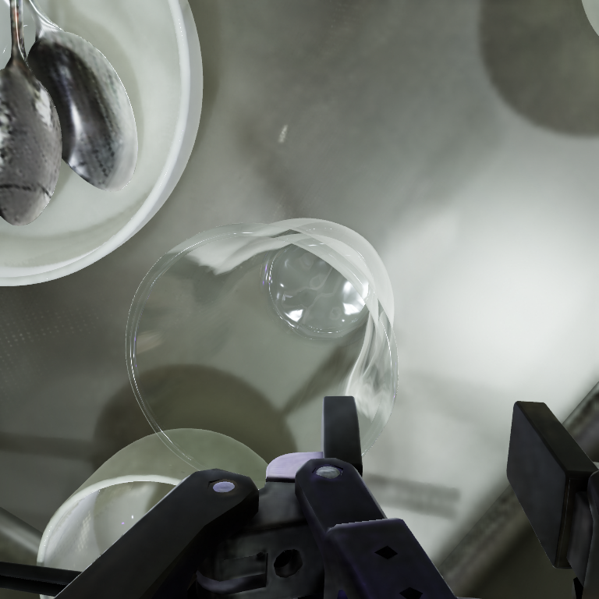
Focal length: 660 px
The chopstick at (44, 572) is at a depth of 27.4 centimetres.
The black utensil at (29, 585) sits 27.6 centimetres from the camera.
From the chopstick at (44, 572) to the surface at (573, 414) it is 24.1 centimetres.
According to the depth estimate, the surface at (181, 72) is 23.3 centimetres from the camera.
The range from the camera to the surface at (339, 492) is 11.1 centimetres.
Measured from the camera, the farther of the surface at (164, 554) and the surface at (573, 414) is the surface at (573, 414).
